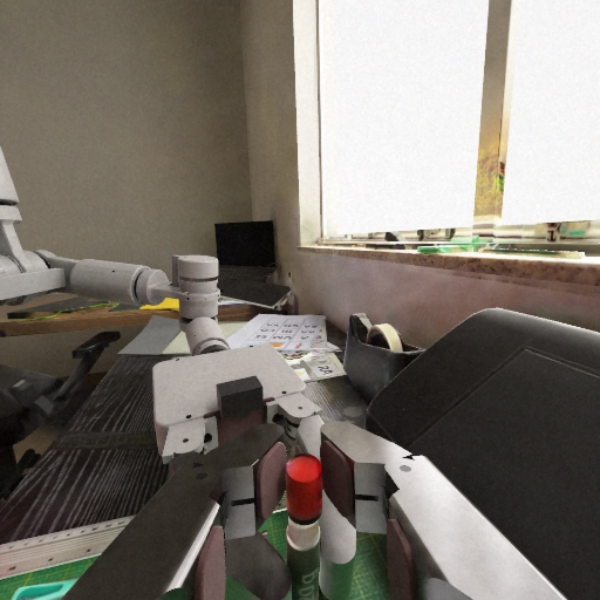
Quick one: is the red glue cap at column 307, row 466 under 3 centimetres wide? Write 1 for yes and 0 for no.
1
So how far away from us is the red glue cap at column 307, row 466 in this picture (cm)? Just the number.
17
